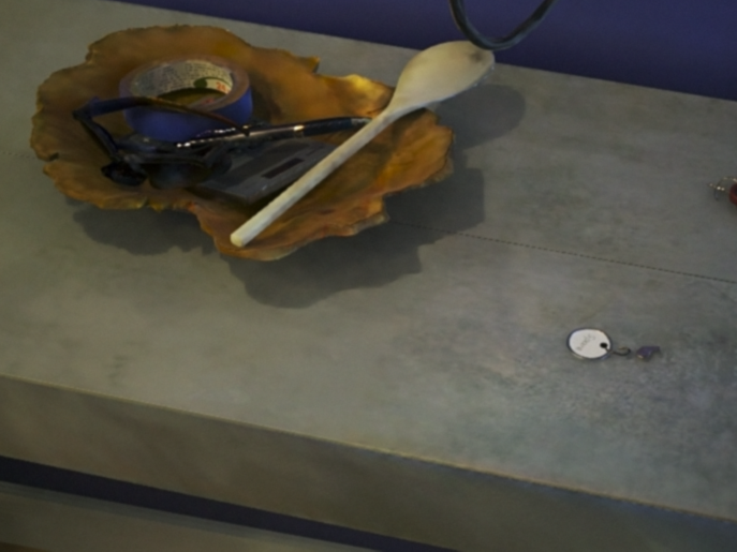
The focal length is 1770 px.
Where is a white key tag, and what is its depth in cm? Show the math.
Pixel: (593, 346)
Endpoints: (566, 340), (630, 349)
Size in pixels = √((630 − 566)² + (349 − 340)²) = 65 px
Real size ≈ 4.4 cm
Depth = focal length × real size ÷ size in pixels = 1770 × 4.4 ÷ 65 = 119.8 cm
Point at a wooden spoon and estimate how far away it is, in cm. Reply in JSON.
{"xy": [427, 77], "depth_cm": 135.0}
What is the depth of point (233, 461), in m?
1.167
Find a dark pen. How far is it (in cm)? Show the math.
Pixel: (319, 128)
Endpoints: (177, 144), (372, 117)
Size in pixels = √((372 − 177)² + (144 − 117)²) = 197 px
Real size ≈ 14.4 cm
Depth = focal length × real size ÷ size in pixels = 1770 × 14.4 ÷ 197 = 129.4 cm
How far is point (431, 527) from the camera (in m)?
1.160
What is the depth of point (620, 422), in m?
1.148
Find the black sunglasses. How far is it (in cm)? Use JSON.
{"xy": [124, 166], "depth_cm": 125.3}
